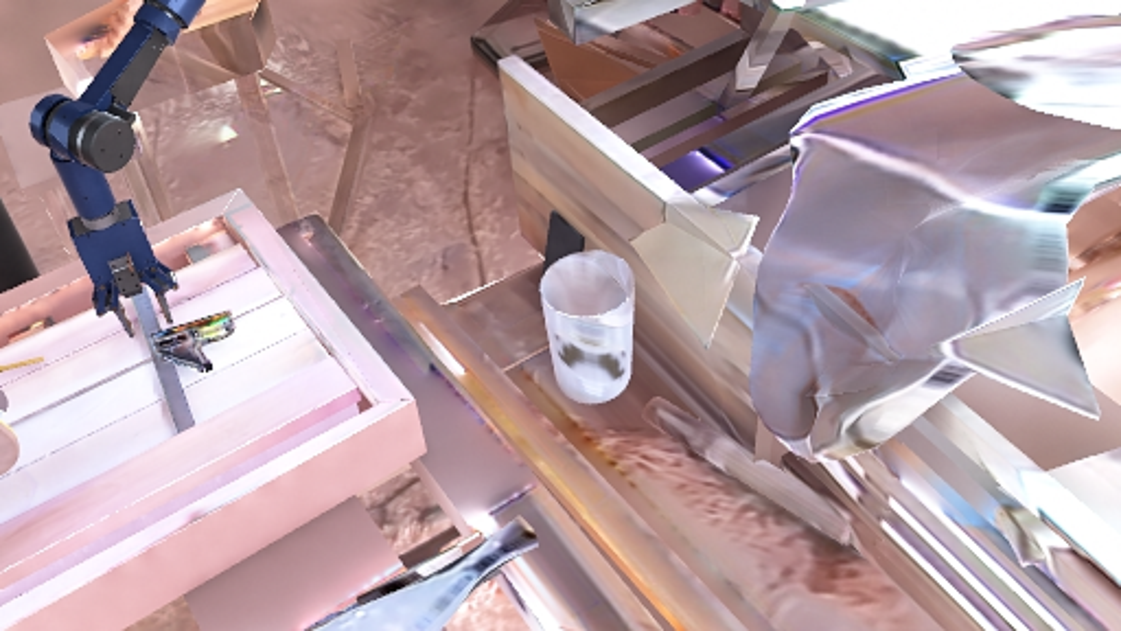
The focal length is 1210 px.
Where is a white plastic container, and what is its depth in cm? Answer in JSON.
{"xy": [585, 290], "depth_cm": 174.9}
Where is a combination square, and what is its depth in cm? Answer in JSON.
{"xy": [169, 351], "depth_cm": 158.7}
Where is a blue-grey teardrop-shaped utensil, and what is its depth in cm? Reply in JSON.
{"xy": [452, 581], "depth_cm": 139.4}
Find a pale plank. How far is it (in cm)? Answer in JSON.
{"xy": [60, 380], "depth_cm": 157.4}
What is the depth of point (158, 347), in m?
1.592
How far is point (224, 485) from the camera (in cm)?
147.3
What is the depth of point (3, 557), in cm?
135.0
